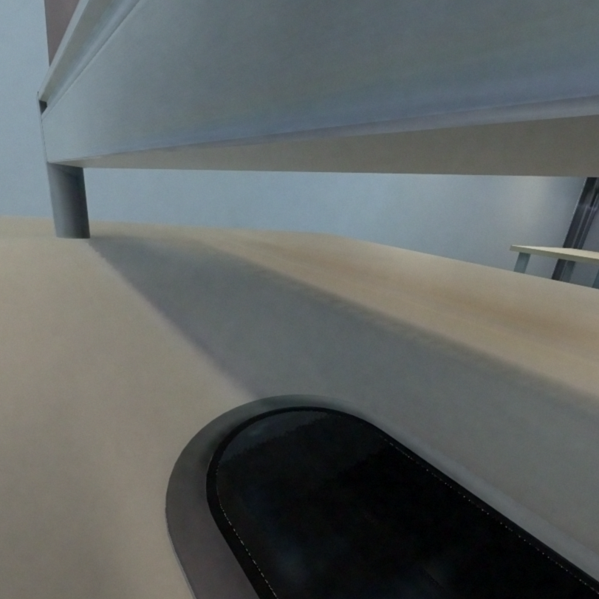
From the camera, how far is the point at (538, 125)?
Close to 2.8 cm.

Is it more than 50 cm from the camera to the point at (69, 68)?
no

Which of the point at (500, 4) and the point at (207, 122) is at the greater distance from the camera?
Probably the point at (207, 122).

